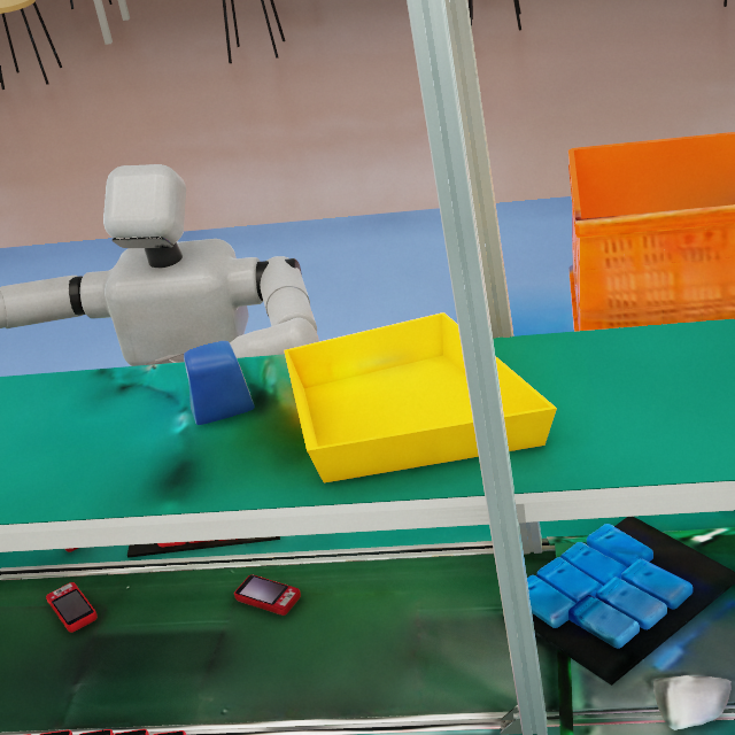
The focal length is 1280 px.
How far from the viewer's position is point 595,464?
1.895 meters

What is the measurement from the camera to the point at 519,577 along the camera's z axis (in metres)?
1.923

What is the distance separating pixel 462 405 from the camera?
81.23 inches

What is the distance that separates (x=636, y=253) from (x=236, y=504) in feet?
5.595

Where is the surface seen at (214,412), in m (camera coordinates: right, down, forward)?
(-0.254, 0.075, 2.129)

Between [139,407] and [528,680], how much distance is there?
0.796 metres

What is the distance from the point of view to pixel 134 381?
2281 millimetres

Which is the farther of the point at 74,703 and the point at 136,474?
the point at 74,703

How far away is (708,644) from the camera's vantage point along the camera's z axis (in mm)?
2209

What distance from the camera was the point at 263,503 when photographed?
1.934 metres

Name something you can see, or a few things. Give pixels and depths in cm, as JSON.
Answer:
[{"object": "blue case", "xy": [625, 597], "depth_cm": 229.2}, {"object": "black tray", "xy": [595, 655], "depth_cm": 221.7}, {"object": "terminal", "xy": [285, 601], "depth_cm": 243.8}, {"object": "yellow bin", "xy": [372, 404], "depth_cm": 210.4}, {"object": "blue block", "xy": [213, 393], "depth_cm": 211.2}]

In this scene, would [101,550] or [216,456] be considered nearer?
[216,456]

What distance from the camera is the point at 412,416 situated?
2060mm

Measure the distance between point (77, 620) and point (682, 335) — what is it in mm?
1258

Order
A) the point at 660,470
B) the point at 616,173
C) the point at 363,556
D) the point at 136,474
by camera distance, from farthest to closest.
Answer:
the point at 616,173, the point at 363,556, the point at 136,474, the point at 660,470

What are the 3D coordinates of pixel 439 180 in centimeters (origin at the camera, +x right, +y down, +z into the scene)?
(8.9, -23.0, 158.4)

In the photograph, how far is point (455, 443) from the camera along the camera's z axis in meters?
1.926

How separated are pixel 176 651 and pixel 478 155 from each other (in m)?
1.078
